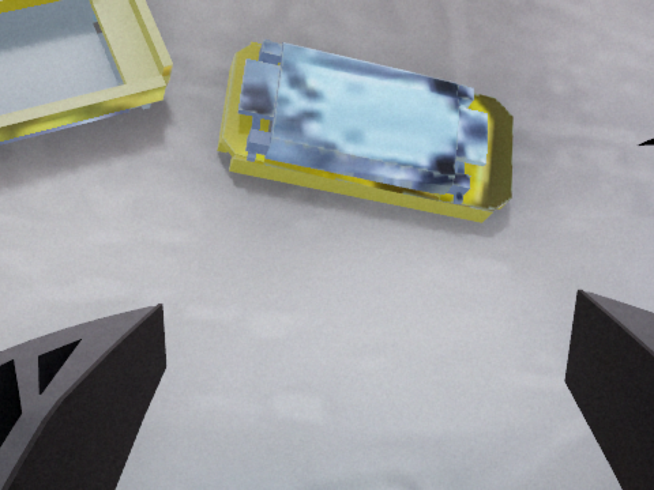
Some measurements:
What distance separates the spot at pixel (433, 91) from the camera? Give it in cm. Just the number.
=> 20.2
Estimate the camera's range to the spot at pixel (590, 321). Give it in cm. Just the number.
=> 13.5
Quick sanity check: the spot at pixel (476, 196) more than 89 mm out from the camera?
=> yes
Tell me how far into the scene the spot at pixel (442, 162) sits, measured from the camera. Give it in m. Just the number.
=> 0.196
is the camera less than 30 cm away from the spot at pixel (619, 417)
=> yes
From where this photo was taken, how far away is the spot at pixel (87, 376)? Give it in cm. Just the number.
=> 11.1
